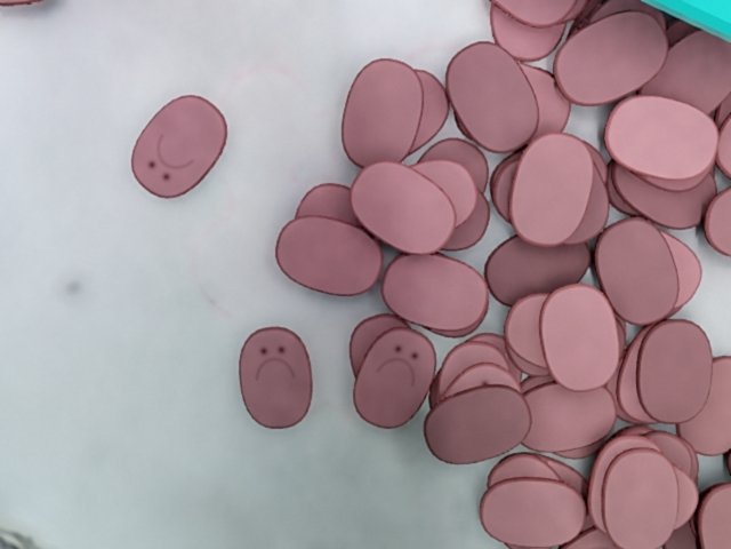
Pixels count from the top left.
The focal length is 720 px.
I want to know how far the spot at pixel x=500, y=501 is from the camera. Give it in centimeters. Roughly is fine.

I'd estimate 24 centimeters.

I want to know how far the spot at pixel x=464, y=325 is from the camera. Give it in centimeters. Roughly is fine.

I'd estimate 23 centimeters.

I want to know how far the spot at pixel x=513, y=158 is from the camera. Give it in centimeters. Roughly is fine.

I'd estimate 23 centimeters.

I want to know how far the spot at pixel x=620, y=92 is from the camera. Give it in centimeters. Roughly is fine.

I'd estimate 22 centimeters.

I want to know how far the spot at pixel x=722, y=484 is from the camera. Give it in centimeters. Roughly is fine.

I'd estimate 23 centimeters.

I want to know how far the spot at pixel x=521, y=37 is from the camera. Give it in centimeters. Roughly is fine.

I'd estimate 22 centimeters.

